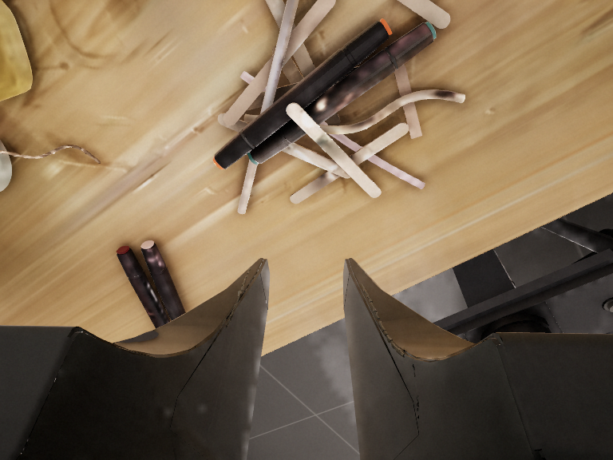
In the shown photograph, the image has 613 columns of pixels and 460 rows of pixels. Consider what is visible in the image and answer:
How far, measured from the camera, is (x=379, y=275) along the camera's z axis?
0.384 metres

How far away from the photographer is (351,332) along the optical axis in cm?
12.5

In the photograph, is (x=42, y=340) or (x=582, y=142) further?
(x=582, y=142)

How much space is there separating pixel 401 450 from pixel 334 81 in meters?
0.244

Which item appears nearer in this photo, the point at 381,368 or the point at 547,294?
the point at 381,368

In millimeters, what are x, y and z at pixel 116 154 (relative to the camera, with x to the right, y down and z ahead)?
(-159, -63, 333)

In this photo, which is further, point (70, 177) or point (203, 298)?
point (203, 298)

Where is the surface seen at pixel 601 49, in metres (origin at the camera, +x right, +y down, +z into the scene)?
(0.198, -0.121, 0.267)

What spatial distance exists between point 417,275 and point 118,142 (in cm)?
28.9

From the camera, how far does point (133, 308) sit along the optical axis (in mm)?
431

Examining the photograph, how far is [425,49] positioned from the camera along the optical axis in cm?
27.4

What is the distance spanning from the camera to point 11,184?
355 millimetres

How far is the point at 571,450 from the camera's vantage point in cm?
2.8

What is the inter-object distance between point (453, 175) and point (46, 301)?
17.08 inches

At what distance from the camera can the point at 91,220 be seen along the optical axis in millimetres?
371

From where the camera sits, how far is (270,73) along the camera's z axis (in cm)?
27.2

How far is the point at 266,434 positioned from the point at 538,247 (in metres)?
1.437

